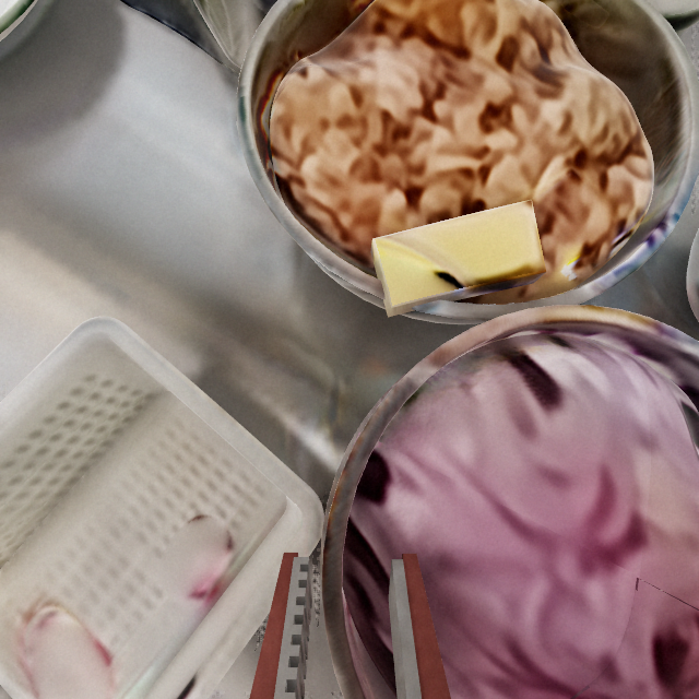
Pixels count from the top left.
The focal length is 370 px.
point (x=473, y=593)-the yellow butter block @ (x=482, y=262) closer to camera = point (x=473, y=593)
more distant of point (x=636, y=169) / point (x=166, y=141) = point (x=166, y=141)
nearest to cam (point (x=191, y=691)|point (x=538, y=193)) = point (x=191, y=691)
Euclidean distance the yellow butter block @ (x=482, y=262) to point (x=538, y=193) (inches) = 2.2
